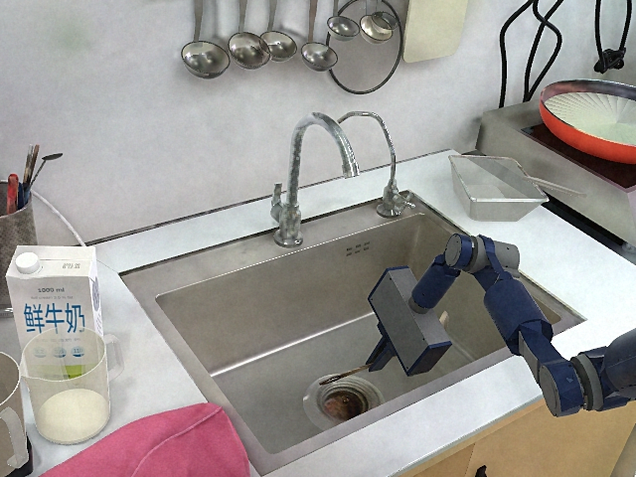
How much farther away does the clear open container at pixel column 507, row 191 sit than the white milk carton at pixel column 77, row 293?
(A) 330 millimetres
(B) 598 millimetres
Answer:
B
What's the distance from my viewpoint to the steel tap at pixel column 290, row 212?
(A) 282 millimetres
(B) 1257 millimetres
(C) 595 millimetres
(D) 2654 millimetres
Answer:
B
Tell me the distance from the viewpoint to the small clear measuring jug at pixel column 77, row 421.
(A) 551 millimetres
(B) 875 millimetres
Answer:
B
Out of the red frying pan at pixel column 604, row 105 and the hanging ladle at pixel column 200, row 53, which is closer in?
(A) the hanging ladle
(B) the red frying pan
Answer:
A
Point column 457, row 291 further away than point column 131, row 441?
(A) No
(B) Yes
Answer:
B
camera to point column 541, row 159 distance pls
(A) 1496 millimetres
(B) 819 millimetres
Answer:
A
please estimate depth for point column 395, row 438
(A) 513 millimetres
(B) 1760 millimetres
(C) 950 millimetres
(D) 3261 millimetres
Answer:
C
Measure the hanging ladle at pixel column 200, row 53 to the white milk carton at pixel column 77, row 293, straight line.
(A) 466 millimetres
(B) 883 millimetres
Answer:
A
